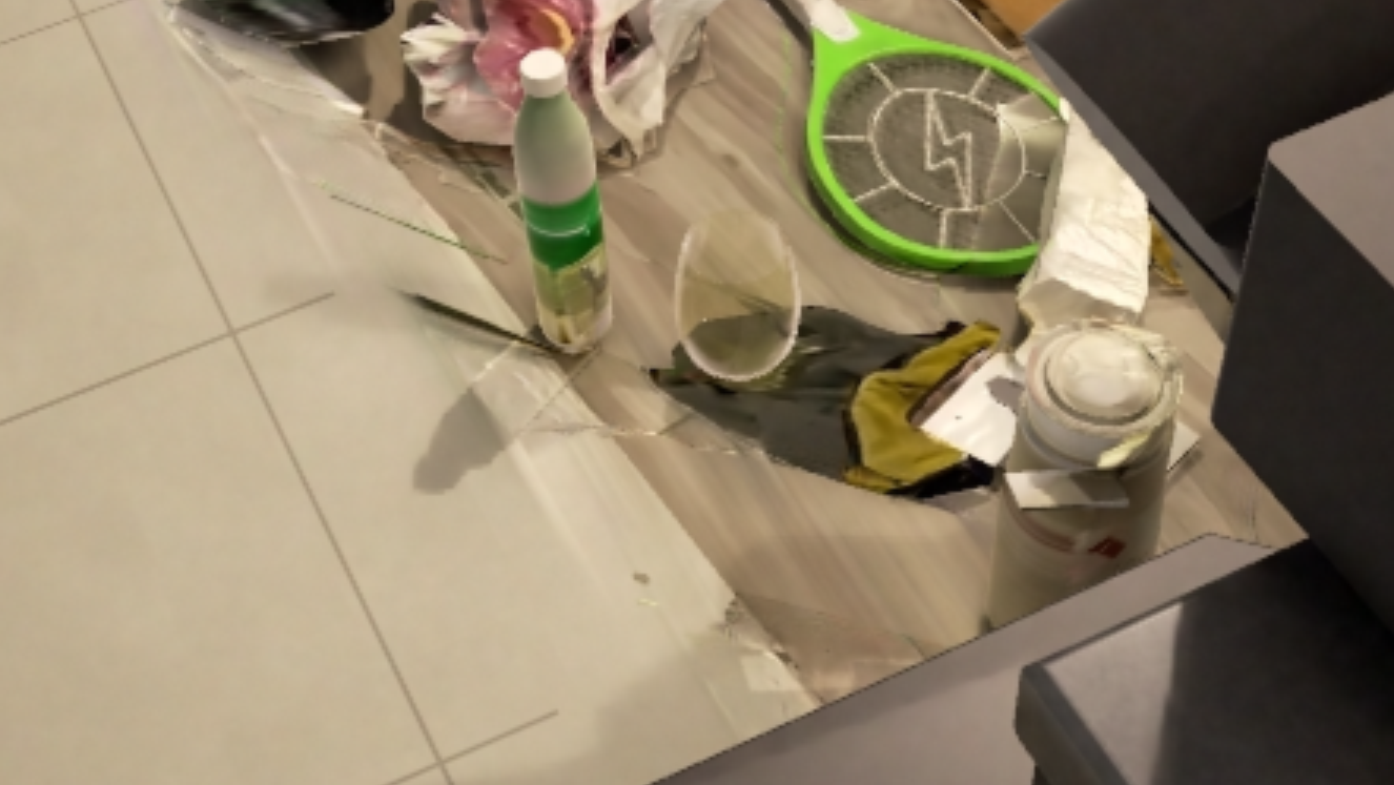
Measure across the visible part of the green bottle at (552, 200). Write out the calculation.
Real size: about 5.3 cm
Opposite edges: (520, 205), (598, 194)
Size in pixels = sqrt((598 - 520)^2 + (205 - 194)^2) = 79 px
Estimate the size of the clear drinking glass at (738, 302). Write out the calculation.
Real size: about 11.9 cm
Opposite edges: (738, 208), (738, 381)
Size in pixels = 381 - 208 = 173 px
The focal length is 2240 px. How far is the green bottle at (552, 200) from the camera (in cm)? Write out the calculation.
Depth = focal length * real size / size in pixels = 2240 * 5.3 / 79 = 150.3 cm
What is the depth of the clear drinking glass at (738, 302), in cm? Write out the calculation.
Depth = focal length * real size / size in pixels = 2240 * 11.9 / 173 = 154.1 cm
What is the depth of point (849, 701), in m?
1.108
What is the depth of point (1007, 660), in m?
1.115
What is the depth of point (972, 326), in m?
1.544
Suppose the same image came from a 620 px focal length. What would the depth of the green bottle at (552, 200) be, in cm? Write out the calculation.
Depth = focal length * real size / size in pixels = 620 * 5.3 / 79 = 41.6 cm
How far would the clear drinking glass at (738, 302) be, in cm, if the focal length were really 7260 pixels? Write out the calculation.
Depth = focal length * real size / size in pixels = 7260 * 11.9 / 173 = 499.4 cm
